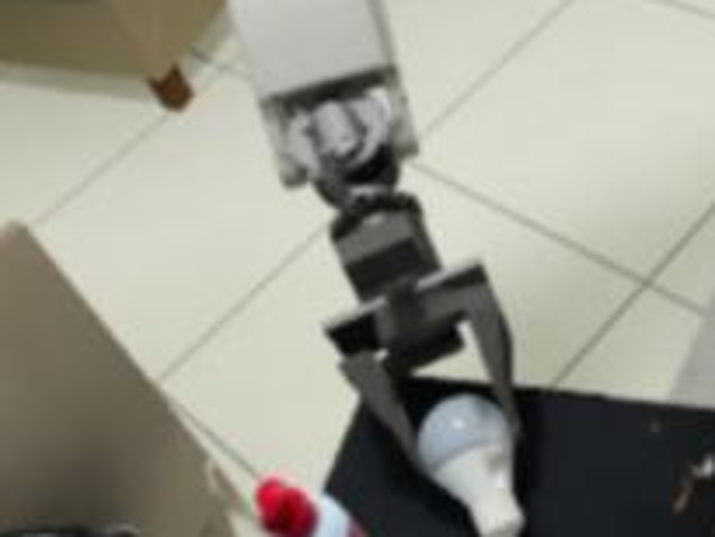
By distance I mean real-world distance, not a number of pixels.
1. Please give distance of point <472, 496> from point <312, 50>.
~29.2 centimetres
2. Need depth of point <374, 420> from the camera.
~77.4 centimetres
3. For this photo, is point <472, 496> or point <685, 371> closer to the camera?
point <472, 496>
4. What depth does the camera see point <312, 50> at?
~75.1 centimetres
